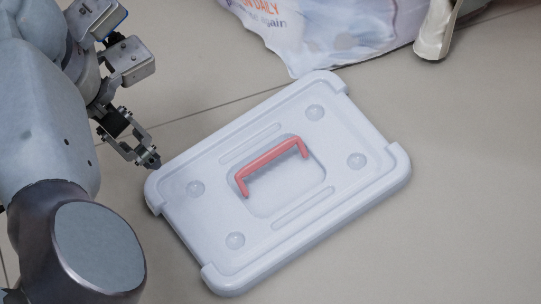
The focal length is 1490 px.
> How far off is the white plastic lid located at (291, 139) from the spot at (101, 272)? Roughly is fine.
0.7 metres
> Give me the direct distance from the spot at (126, 248) to the spot at (505, 123). Roughly is fine.
0.8 metres
> Who is nearer to the camera, the spot at (427, 155) or the spot at (126, 248)?
the spot at (126, 248)
> So how far away from us is the spot at (540, 154) in this picture? Roughly is fine.
1.8 metres
> Quick check: how far is the spot at (431, 303) from the spot at (440, 232)? Roughly is fine.
0.1 metres
